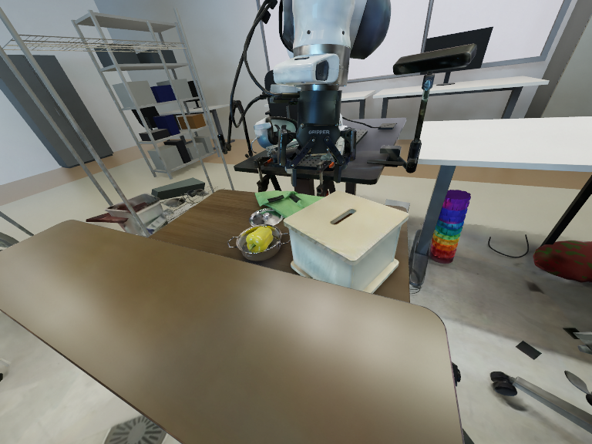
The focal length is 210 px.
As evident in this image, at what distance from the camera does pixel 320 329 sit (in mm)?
181

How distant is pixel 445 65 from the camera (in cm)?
48.2

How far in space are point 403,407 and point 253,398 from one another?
100mm

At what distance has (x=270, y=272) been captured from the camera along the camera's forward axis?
0.787ft

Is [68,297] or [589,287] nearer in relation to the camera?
[68,297]

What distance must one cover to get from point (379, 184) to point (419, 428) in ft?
7.401

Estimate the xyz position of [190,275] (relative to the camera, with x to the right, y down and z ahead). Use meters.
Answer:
(-0.126, 0.064, 0.250)

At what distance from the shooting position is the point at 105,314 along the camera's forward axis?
0.218 metres

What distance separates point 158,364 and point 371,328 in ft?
0.589

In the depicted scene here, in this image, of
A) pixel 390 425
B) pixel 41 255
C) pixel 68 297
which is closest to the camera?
pixel 390 425

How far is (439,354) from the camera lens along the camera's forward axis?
0.156 m

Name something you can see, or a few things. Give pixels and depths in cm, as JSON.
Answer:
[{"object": "wooden box", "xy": [355, 244], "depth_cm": 28.5}, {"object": "yellow bell pepper", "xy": [264, 237], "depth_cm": 44.2}, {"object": "silver pot lid", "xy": [270, 213], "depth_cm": 58.8}]

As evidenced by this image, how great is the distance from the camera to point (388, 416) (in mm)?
132

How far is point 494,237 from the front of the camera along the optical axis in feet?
4.504

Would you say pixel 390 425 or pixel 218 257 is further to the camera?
pixel 218 257

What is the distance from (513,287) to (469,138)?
81.2 cm

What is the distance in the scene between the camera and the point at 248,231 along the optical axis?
19.25 inches

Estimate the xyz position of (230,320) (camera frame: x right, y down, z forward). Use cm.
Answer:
(-6.2, 9.3, 19.7)
